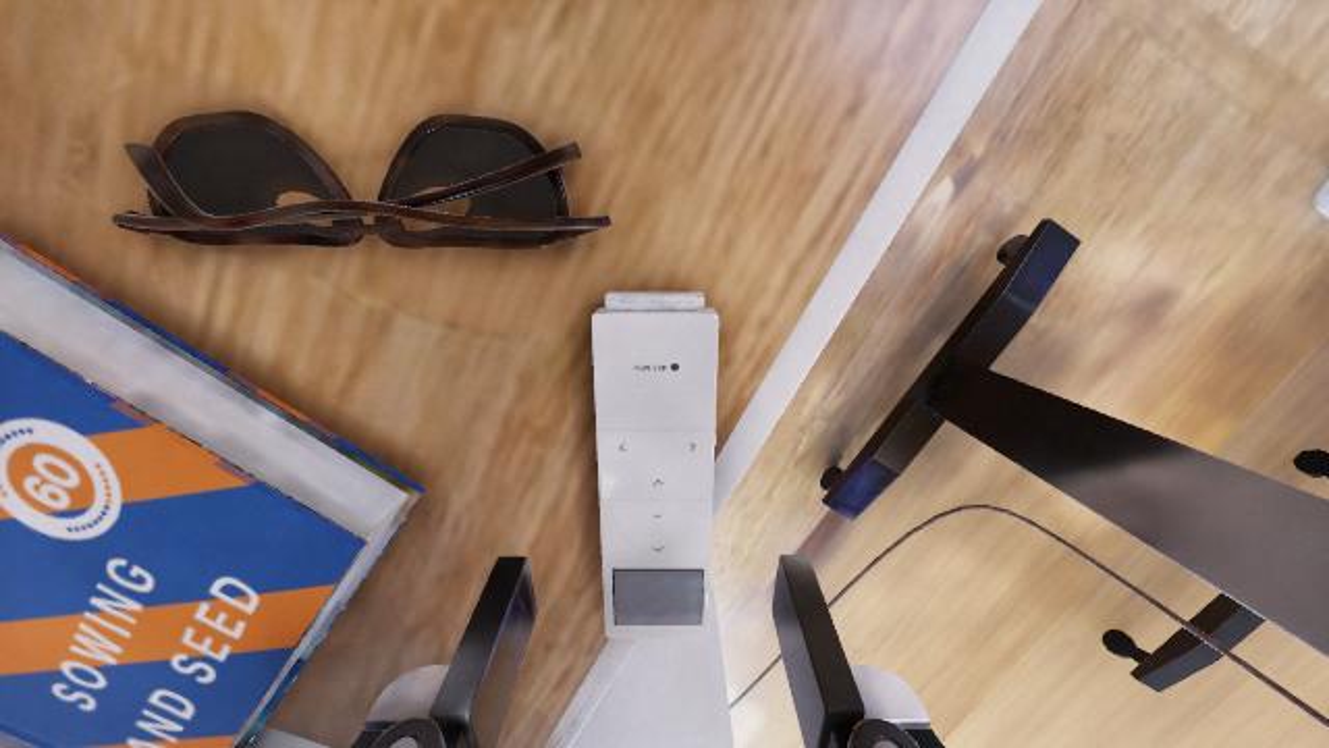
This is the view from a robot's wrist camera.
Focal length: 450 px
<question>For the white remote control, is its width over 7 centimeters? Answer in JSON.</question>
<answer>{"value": false}</answer>
